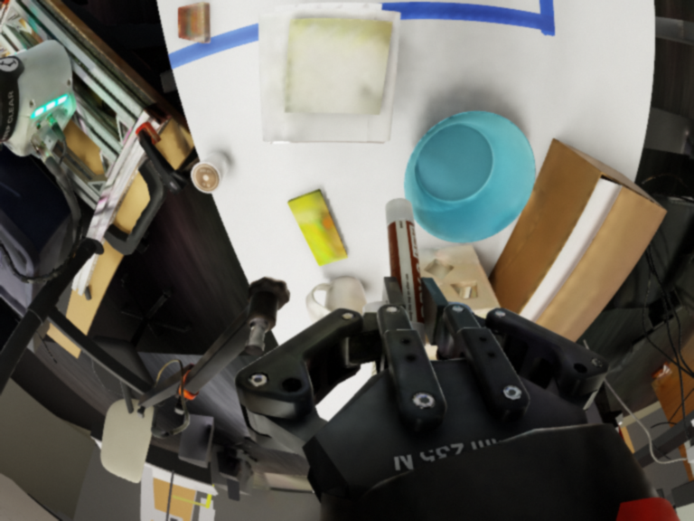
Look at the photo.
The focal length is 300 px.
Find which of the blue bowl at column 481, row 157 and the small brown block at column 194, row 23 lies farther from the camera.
The blue bowl

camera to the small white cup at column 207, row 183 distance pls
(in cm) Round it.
About 37 centimeters

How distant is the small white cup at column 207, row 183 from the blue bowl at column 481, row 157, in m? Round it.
About 0.38 meters

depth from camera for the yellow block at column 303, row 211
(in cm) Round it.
About 43 centimeters

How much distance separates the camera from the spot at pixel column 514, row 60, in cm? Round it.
About 30 centimeters

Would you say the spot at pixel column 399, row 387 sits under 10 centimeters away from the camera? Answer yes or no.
Yes

